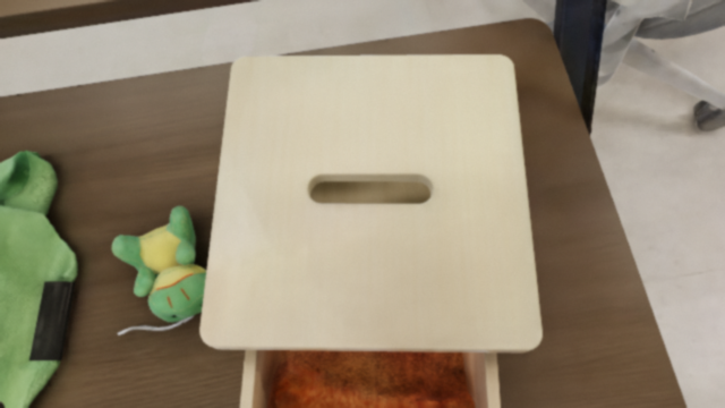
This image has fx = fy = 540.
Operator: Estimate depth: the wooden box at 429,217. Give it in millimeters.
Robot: Roughly 249 mm.
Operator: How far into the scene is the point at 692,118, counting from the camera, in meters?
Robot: 1.192 m.
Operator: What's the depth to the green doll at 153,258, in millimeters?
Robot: Maybe 334 mm.
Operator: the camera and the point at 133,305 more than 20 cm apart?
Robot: yes
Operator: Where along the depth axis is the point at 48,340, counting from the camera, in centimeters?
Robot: 33.5 cm.
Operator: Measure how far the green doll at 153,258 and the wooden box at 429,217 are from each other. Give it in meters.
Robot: About 0.184 m apart.
